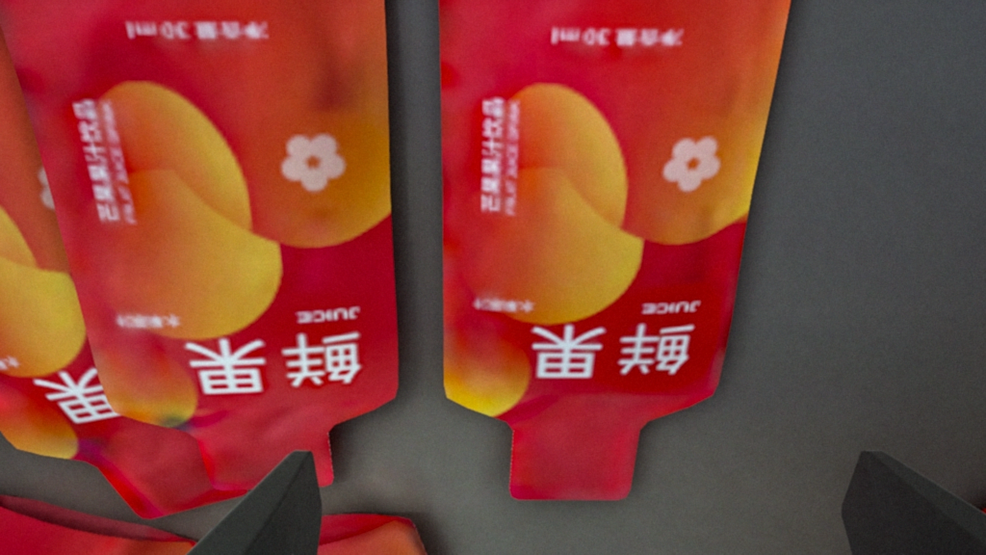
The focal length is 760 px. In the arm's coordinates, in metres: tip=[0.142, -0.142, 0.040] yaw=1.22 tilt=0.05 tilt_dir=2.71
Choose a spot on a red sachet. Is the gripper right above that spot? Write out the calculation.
Red sachet: pixel (558, 122)
Spot straight below the gripper: (554, 285)
Offset right in the picture ~ -0.001 m
Offset up in the picture ~ 0.038 m
Picture right, in the arm's axes = (cos(yaw), sin(yaw)) = (cos(1.22), sin(1.22)) = (0.344, 0.939)
Picture up, in the arm's axes = (-sin(yaw), cos(yaw)) = (-0.939, 0.344)
Move = offset right * picture right + offset up * picture up = -0.001 * (0.344, 0.939) + 0.038 * (-0.939, 0.344) = (-0.036, 0.012) m
Target = tip + move = (0.142, -0.142) + (-0.036, 0.012) = (0.106, -0.130) m
Distance to move = sqrt((-0.036)**2 + 0.012**2) = 0.038 m
Lined up (within 0.02 m)? 0.038 >= 0.02, so no
